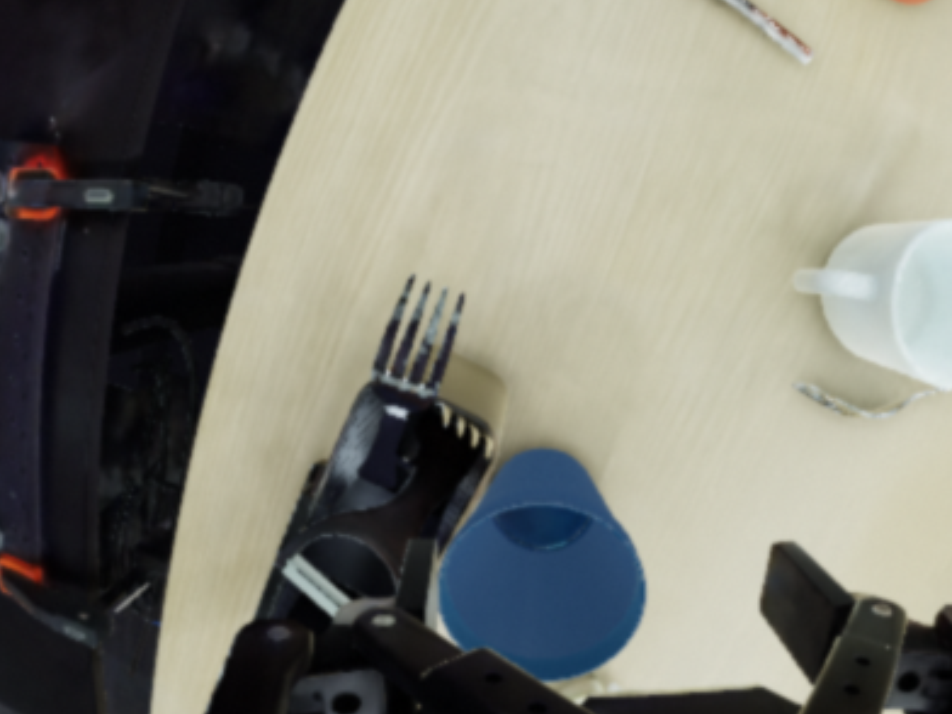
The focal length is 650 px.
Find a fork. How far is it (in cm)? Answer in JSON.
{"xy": [414, 401], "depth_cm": 24.0}
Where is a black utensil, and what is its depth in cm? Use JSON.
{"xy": [367, 525], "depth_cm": 26.9}
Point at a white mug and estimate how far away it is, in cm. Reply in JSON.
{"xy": [897, 273], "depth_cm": 23.4}
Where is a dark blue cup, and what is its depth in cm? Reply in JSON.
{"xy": [576, 608], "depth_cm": 30.9}
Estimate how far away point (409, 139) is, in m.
0.319
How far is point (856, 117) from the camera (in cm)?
29.3
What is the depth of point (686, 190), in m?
0.316
